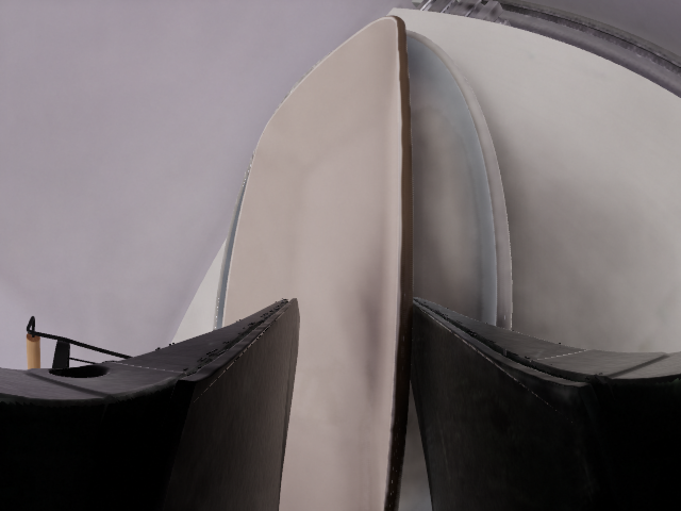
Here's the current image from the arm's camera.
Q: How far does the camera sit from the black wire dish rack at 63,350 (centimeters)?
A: Close to 21.9cm.
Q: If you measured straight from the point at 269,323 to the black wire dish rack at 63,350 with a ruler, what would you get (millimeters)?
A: Just about 314mm.
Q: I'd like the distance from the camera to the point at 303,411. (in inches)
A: About 5.9in from the camera.
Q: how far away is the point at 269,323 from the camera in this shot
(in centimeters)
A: 6.5cm, roughly.
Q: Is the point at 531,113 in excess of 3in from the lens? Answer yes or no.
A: yes
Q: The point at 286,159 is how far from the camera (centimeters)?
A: Maybe 22.0cm.
